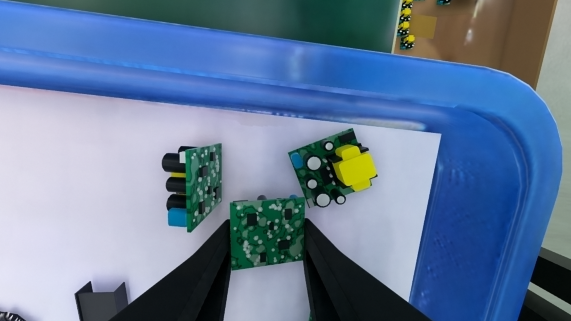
1. How do the spot at pixel column 528, row 35 and the spot at pixel column 385, row 63 compare, which is closer to the camera?
The spot at pixel column 385, row 63
2. From this vantage point, how far off is the green circuit board near column 267, row 239? Round it.
Around 4 inches
3. How far is the spot at pixel column 289, row 170 from where the picture was taken? Round it.
Around 4 inches
4. How far does the camera sit from the spot at pixel column 113, row 114? Round it.
Around 4 inches
